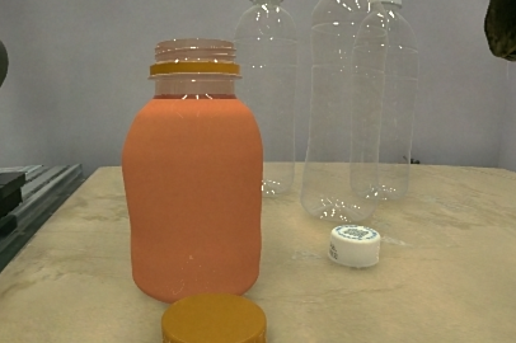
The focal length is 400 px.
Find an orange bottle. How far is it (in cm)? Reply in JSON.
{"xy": [215, 212], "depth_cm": 15.5}
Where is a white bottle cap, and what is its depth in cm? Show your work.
Pixel: (347, 253)
Edges: (330, 243), (378, 249)
Apparent size = sqrt((378 - 330)**2 + (249 - 243)**2) = 48 px
Physical size ~ 2.8 cm
Depth = focal length * physical size / apparent size = 400 * 2.8 / 48 = 23.3 cm
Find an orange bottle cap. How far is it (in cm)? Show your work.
Pixel: (211, 318)
Edges: (161, 334), (266, 334)
Apparent size = 266 - 161 = 105 px
Physical size ~ 3.7 cm
Depth = focal length * physical size / apparent size = 400 * 3.7 / 105 = 14.1 cm
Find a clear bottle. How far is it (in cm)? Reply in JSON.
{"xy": [356, 12], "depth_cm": 23.4}
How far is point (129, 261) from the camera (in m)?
0.22
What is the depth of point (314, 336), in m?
0.15
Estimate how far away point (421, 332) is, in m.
0.15
